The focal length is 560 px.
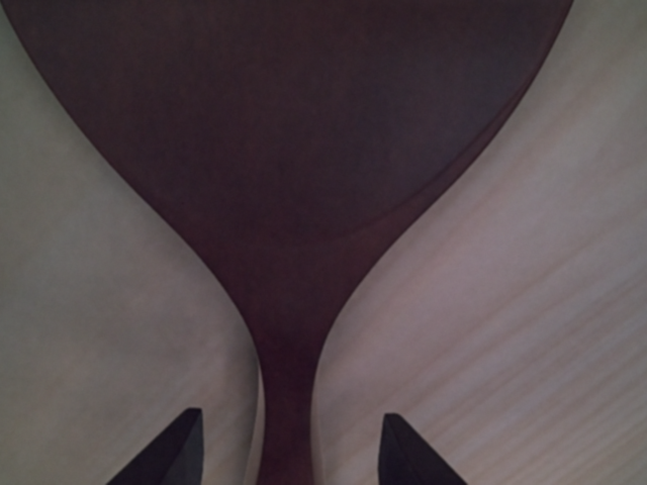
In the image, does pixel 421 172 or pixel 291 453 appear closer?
pixel 421 172

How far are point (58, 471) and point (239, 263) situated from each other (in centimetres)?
8.3

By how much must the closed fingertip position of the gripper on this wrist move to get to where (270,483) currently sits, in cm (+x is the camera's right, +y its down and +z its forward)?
(-0.6, 1.5, 1.4)

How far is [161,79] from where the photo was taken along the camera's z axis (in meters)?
0.078

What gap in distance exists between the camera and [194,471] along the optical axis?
0.329ft

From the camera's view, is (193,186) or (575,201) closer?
(193,186)

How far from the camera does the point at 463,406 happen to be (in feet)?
0.471

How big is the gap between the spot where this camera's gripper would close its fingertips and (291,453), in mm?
10

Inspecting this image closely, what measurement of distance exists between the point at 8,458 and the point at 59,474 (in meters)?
0.012

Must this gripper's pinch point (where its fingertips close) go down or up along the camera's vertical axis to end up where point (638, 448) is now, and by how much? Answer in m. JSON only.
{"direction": "down", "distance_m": 0.023}

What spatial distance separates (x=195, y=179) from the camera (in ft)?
0.274

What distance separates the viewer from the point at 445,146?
0.278 feet

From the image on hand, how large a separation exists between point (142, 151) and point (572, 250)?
90 millimetres

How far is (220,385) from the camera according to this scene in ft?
0.413

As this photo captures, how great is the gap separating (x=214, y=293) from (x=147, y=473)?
0.040 m

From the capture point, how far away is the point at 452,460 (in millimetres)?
156

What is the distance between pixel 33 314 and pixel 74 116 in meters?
0.050

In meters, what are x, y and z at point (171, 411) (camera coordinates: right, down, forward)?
(-0.035, 0.039, 0.128)

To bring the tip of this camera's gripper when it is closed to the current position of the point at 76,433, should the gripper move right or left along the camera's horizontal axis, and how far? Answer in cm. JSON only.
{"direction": "left", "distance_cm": 5.0}

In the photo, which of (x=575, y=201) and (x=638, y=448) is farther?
(x=638, y=448)

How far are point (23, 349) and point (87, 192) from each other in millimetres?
39

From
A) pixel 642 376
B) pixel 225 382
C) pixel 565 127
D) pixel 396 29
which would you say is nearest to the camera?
pixel 396 29

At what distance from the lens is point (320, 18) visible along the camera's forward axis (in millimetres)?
79

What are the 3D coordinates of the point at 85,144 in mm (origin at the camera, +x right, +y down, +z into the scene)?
(-39, -16, 91)

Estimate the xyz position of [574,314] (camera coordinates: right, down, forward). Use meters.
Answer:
(0.059, 0.017, 0.131)

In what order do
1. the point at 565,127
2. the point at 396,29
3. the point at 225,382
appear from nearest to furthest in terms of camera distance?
the point at 396,29 → the point at 565,127 → the point at 225,382

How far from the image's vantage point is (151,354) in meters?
0.117
